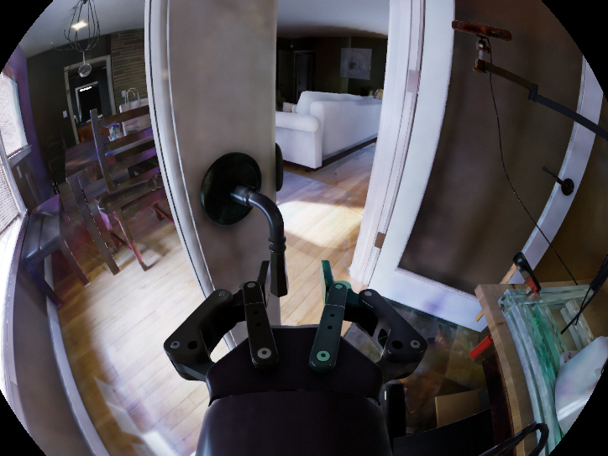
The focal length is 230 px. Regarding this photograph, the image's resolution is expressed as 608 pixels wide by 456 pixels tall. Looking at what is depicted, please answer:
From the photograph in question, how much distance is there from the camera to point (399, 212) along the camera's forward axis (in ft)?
2.992

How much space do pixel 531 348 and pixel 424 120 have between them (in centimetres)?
74.3

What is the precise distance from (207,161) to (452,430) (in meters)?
0.686

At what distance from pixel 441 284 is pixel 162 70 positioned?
122.2 centimetres

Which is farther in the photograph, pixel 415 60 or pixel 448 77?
pixel 415 60

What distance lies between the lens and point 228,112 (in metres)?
0.163

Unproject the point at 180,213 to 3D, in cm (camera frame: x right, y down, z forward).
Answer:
(-10.2, -1.2, 17.2)

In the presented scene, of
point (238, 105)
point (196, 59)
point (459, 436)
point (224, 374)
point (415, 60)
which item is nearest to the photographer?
point (224, 374)

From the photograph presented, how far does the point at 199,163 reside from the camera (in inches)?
6.38

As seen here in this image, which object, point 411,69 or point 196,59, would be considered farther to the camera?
point 411,69

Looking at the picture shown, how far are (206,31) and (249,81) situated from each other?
2.38 inches

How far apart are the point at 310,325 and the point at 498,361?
390 millimetres

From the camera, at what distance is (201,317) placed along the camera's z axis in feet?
0.374

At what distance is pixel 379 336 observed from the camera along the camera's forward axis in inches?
4.93

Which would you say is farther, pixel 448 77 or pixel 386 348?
pixel 448 77

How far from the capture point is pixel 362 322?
0.140 meters

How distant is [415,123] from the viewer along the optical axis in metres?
0.705

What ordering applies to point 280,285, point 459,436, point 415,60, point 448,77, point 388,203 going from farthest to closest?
point 388,203 → point 415,60 → point 448,77 → point 459,436 → point 280,285

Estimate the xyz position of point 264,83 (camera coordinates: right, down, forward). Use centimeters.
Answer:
(-3.5, -13.0, 17.8)

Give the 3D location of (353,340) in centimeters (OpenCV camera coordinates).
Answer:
(24.6, 54.6, 102.1)

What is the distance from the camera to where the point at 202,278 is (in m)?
0.217

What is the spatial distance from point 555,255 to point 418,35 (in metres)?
1.161

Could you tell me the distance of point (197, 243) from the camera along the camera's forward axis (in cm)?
19.3
